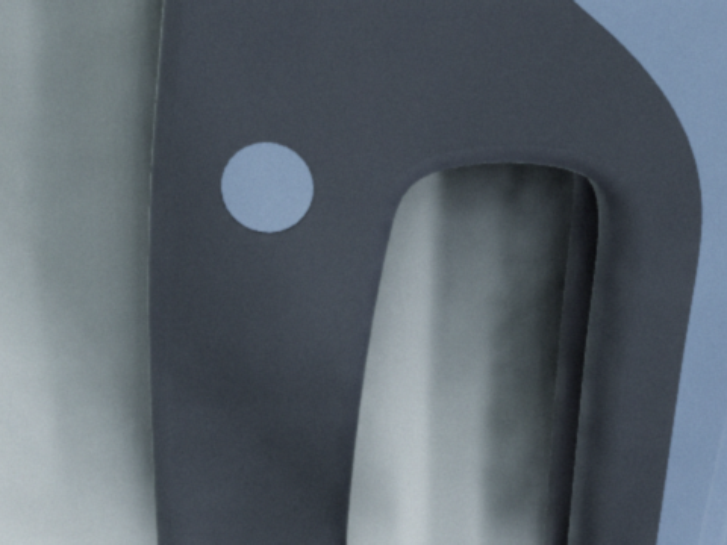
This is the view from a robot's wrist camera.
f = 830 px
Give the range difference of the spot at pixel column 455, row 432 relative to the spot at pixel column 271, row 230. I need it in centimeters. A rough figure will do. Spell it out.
Three centimetres.
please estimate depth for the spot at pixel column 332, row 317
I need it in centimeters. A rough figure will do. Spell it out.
Eight centimetres.
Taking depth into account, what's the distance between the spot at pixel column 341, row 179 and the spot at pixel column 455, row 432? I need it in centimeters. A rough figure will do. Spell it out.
Four centimetres.
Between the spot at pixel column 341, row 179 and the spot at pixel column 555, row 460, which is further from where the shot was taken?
The spot at pixel column 555, row 460.
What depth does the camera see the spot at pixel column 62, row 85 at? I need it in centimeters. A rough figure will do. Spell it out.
Nine centimetres.
